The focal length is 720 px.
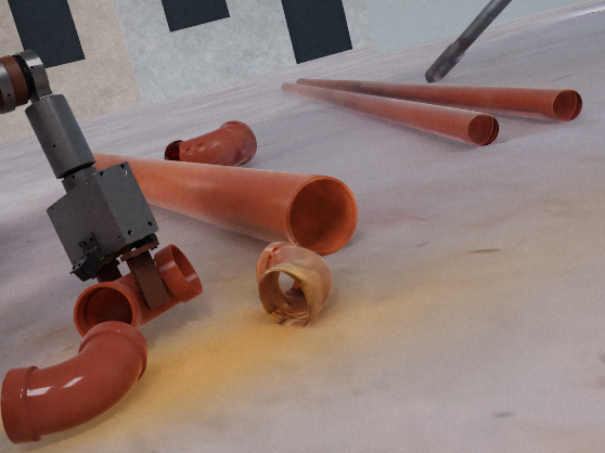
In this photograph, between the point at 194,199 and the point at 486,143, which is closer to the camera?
the point at 194,199

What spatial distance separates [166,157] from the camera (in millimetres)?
1867

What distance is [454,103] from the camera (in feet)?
6.393

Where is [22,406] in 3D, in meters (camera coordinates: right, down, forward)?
(-0.237, 0.153, 0.599)

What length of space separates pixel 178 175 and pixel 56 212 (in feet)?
1.869

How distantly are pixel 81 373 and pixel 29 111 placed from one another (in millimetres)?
322

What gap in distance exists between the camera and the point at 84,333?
762 mm

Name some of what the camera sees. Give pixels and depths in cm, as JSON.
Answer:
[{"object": "orange pipe elbow", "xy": [113, 370], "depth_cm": 64.2}, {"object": "small pipe elbow", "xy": [313, 268], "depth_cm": 76.2}, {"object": "thin orange pipe", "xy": [453, 127], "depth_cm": 146.8}]

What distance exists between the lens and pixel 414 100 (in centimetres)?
229.7

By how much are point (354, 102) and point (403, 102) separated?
550 millimetres

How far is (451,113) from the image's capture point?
1512mm

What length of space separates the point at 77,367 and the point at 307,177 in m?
0.435

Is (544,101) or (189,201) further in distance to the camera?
(544,101)

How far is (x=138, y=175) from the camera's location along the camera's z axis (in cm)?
165.3

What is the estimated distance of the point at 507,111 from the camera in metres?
1.639

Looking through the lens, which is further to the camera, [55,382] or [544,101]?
[544,101]

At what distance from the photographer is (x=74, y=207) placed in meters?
0.797

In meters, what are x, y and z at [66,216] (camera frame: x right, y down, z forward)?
(-0.271, -0.012, 0.817)
